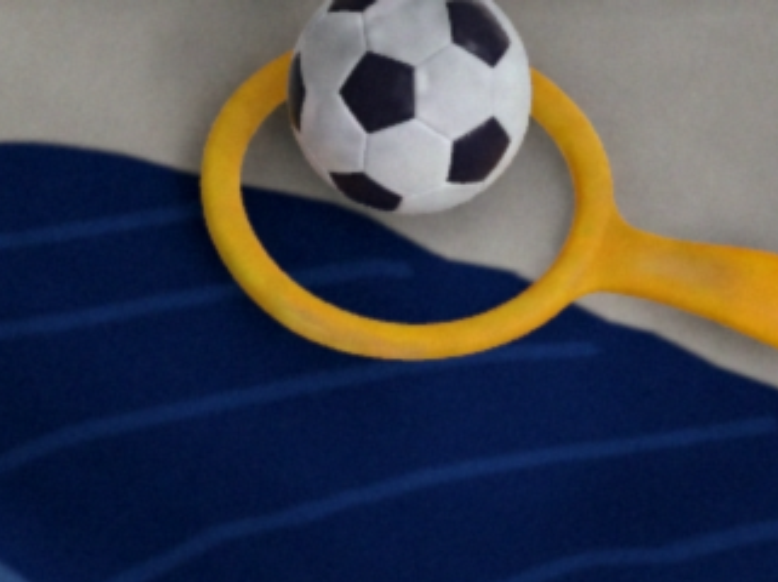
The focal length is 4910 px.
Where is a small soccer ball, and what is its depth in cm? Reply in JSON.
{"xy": [374, 115], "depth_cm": 70.7}
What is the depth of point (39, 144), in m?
0.735
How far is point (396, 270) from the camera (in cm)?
72.5
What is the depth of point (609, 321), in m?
0.723
